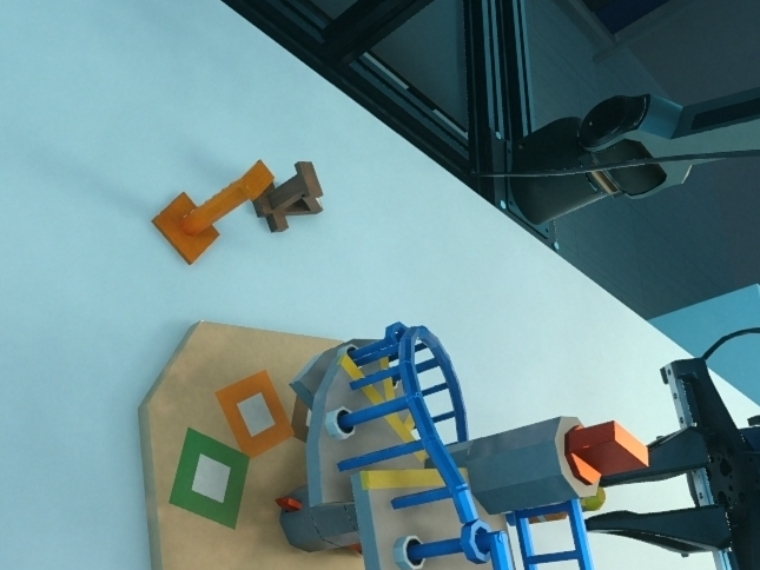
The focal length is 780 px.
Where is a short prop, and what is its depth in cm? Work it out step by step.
Pixel: (292, 200)
Edge pixels: (255, 213), (319, 182)
Apparent size = √((319 - 255)² + (213 - 182)²) = 71 px
Physical size ≈ 5.1 cm
Distance = focal length × physical size / apparent size = 780 × 5.1 / 71 = 56.0 cm
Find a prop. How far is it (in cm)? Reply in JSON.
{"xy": [183, 223], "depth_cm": 49.3}
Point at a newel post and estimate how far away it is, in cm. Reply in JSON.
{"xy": [529, 459], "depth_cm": 36.0}
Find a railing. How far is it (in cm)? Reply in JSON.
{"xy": [347, 421], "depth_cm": 36.0}
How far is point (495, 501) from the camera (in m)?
0.377
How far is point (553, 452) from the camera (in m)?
0.352
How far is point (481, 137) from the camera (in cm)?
89.6
